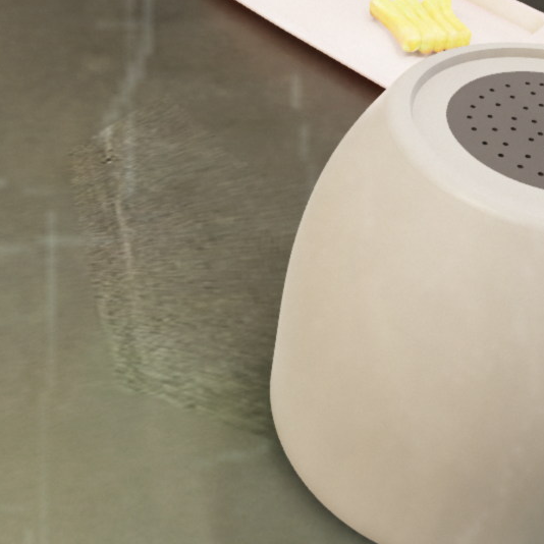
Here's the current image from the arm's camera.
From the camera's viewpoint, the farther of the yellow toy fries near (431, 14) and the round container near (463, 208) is the yellow toy fries.
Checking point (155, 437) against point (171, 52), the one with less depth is point (155, 437).
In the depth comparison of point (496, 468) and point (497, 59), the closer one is point (496, 468).
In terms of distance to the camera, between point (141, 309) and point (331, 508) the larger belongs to point (141, 309).
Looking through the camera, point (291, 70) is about 374 millimeters away.
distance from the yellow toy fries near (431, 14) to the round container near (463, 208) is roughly 319 millimeters
